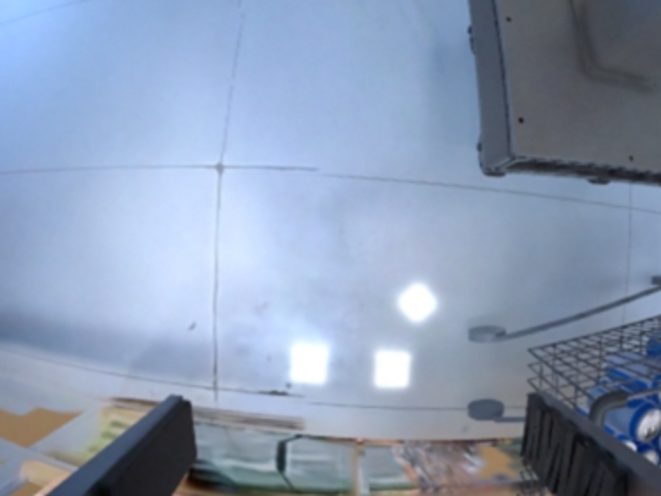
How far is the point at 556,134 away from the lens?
61.5 centimetres

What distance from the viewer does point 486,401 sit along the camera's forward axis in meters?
1.00

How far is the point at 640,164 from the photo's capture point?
60.9 cm

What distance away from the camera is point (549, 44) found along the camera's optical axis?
0.61 metres

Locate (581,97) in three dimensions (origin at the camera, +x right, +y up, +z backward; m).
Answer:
(0.454, 0.275, -0.613)

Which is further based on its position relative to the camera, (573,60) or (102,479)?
(573,60)

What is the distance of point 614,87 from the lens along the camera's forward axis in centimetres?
61.0

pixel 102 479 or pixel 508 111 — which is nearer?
pixel 102 479

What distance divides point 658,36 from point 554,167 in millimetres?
357

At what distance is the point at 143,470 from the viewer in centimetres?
7.2

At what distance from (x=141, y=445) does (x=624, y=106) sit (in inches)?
34.08

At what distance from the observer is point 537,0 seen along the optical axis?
615 mm

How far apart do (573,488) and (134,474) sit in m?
0.10

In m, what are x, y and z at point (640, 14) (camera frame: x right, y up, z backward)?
(0.482, 0.367, -0.435)

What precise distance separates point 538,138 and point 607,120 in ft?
0.54

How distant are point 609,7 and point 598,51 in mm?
89

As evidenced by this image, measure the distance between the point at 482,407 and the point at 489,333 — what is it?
213 millimetres

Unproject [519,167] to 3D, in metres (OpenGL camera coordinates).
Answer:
(0.378, 0.161, -0.750)

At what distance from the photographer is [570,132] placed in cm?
61.4

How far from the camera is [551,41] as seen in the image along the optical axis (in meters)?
0.61
